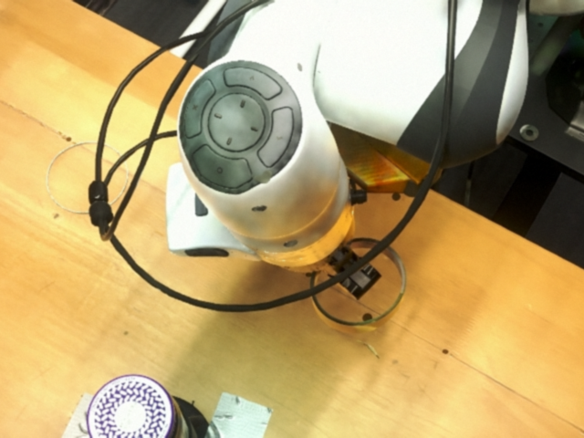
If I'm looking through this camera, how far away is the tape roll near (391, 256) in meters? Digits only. 0.849
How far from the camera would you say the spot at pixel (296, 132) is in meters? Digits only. 0.518
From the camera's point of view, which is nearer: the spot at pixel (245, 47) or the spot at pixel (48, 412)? spot at pixel (245, 47)
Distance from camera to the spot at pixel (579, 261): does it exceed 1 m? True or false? True
